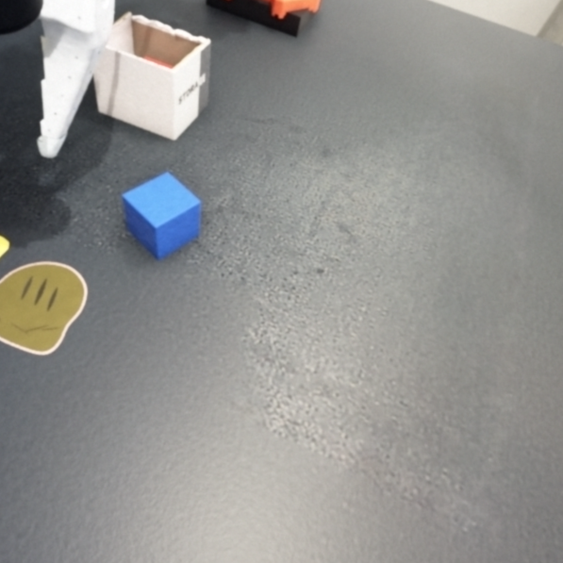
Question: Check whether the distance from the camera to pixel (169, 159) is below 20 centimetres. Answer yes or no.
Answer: No.

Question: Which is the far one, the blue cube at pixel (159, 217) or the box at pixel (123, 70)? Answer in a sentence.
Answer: The box is the farther one.

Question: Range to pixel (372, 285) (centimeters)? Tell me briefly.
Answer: Approximately 24.4 centimetres.

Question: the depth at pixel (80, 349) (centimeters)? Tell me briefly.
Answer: Roughly 18.9 centimetres from the viewpoint.

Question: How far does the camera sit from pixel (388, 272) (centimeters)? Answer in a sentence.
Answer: The depth is 25.2 centimetres.

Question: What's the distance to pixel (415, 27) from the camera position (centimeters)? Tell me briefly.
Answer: Depth: 46.0 centimetres.

